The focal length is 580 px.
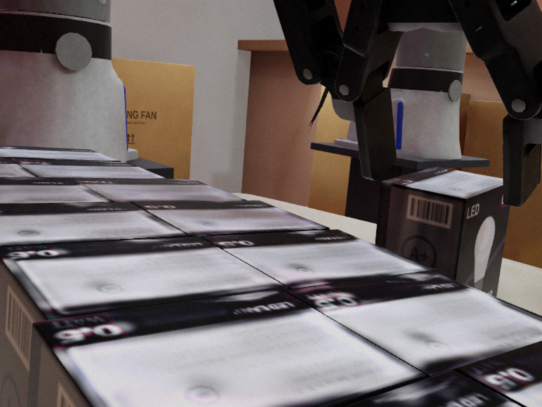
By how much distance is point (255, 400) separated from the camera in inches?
3.04

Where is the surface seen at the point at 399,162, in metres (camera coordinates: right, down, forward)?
(0.197, -0.063, 0.894)

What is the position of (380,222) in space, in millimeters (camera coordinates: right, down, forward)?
(47, 8, 249)

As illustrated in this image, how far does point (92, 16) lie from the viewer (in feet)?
1.804

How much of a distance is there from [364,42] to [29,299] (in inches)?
6.47

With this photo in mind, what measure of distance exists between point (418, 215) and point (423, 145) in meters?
0.712

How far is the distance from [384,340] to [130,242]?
6.5 cm

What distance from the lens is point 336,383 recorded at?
8.5 centimetres

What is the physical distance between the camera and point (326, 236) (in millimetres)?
170

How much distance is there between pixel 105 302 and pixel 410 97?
876 mm

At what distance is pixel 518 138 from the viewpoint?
0.683ft

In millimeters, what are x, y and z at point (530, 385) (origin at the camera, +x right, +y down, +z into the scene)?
(42, 29, 93)

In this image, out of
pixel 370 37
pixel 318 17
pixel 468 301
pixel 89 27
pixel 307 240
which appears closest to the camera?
pixel 468 301

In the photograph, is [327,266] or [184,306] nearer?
[184,306]

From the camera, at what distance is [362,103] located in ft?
0.809

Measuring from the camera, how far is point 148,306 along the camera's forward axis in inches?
4.04

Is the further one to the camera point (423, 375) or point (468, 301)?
point (468, 301)

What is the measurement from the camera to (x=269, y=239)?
0.157 m

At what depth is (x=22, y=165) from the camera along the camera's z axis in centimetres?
21.6

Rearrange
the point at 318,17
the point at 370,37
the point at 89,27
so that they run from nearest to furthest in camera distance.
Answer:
the point at 370,37 < the point at 318,17 < the point at 89,27

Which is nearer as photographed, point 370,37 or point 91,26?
point 370,37

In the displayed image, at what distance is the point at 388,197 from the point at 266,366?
167mm

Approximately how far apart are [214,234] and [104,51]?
0.467 m
